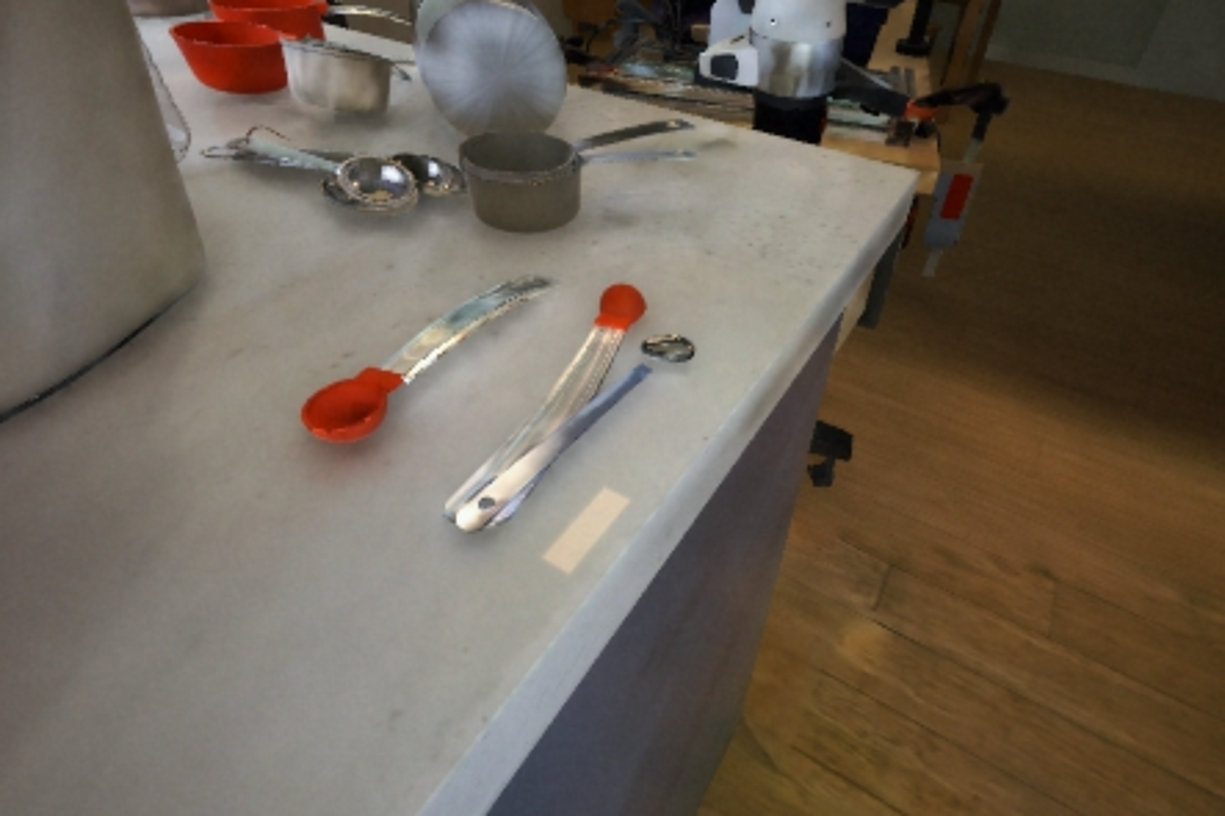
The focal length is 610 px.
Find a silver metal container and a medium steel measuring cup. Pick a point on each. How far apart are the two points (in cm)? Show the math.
Silver metal container: pixel (479, 45), depth: about 33.3 cm
Medium steel measuring cup: pixel (305, 73), depth: about 36.6 cm
Difference in the image plane: about 11.6 cm
Depth difference = 36.6 - 33.3 = 3.3 cm
Straight-line distance = sqrt(difference in the image plane^2 + depth difference^2) = sqrt(11.6^2 + 3.3^2) = 12.1 cm
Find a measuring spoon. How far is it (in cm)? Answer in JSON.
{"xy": [327, 410], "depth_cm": 19.7}
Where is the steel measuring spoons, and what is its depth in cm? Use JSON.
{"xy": [363, 178], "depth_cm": 31.4}
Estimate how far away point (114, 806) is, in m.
0.123
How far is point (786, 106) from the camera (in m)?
0.576
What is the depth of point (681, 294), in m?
0.271
